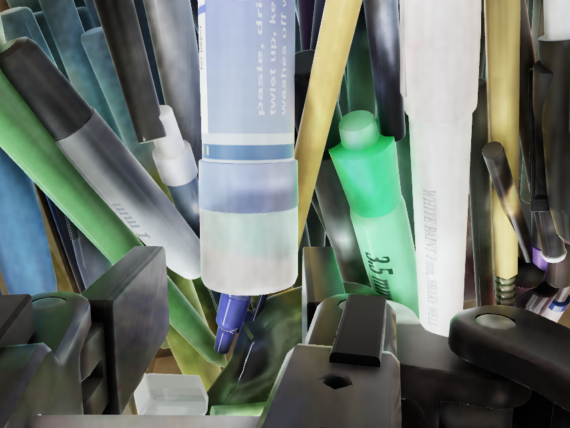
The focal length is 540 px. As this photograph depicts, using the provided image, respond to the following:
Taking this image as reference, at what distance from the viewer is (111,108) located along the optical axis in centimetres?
16.4

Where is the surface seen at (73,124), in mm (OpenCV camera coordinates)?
(-45, -19, 116)

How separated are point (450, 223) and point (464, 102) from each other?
0.036 m

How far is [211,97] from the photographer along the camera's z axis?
12.1cm

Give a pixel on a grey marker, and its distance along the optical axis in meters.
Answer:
[134, 206], 0.130 meters

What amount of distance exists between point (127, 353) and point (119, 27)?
7.1 centimetres

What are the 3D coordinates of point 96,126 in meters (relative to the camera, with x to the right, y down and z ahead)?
(-0.041, -0.019, 0.119)

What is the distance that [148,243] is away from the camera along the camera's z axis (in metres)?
0.139

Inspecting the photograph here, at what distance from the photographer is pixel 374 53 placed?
12.6 centimetres

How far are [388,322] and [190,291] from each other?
0.111m

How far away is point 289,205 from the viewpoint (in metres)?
0.127

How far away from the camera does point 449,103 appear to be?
0.397 ft

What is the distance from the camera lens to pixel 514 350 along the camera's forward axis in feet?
0.215

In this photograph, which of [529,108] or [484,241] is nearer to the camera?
[529,108]

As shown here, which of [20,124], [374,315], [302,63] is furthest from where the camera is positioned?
[302,63]

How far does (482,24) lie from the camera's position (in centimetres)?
15.0

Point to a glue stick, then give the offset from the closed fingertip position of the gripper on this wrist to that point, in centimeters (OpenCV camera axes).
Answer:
[264,81], offset (0.7, -4.6, -0.8)

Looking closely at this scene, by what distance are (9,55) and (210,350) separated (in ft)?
0.370
